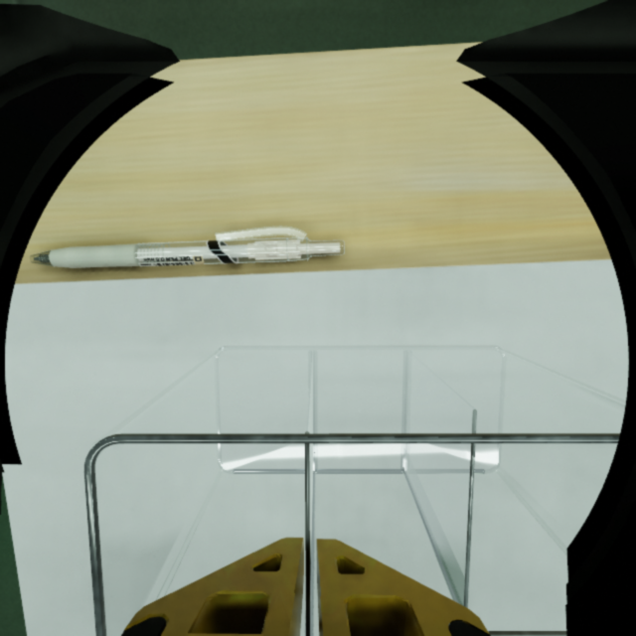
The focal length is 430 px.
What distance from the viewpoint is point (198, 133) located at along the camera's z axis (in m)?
0.196

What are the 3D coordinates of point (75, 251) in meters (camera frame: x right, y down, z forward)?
(-0.111, -0.030, 0.195)

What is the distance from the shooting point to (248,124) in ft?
0.639

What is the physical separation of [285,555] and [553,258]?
17.9 cm

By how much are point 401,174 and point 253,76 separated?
80 mm

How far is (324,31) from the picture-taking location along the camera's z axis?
30.57 inches

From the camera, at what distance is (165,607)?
7.0 cm

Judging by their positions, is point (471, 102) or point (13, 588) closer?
point (471, 102)

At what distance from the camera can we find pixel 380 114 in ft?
0.632

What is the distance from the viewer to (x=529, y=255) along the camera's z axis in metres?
0.199

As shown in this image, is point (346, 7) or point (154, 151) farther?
point (346, 7)

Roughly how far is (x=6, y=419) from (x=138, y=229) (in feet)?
0.680

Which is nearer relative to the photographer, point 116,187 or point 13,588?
point 116,187

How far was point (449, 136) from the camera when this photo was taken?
193mm

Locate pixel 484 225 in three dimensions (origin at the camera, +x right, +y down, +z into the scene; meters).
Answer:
(0.077, -0.043, 0.198)

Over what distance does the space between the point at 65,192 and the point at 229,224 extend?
7.9 cm

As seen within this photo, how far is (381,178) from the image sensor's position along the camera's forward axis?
0.196 metres
